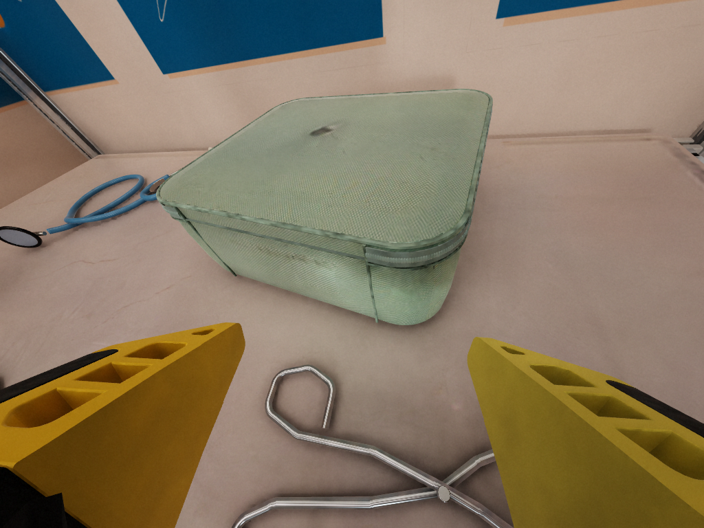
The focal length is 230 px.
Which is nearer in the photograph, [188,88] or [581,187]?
[581,187]

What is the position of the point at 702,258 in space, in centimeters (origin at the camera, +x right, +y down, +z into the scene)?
(27.1, -0.5, 18.1)

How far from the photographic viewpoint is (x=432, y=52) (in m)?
0.308

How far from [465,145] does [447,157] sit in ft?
0.071

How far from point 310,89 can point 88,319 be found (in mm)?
423

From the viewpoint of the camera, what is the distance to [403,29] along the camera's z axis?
0.979 ft

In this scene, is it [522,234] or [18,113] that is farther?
[18,113]

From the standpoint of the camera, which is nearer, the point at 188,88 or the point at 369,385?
the point at 369,385

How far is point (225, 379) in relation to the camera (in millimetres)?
87

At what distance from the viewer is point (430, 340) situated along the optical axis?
0.572 feet

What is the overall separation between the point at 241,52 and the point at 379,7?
0.223m

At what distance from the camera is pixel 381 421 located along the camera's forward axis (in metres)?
0.147

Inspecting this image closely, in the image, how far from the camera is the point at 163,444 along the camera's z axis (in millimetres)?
61

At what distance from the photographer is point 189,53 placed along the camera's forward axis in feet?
1.280

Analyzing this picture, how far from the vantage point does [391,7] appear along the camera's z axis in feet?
0.942

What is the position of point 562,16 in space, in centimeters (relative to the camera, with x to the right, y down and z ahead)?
(23.1, -27.2, 25.7)

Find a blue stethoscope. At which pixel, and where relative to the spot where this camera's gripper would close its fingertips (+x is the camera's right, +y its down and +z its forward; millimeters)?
(73,221), offset (-426, -97, 262)

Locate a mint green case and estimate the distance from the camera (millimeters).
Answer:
(316, 202), 142 millimeters

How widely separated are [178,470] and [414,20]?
443 millimetres
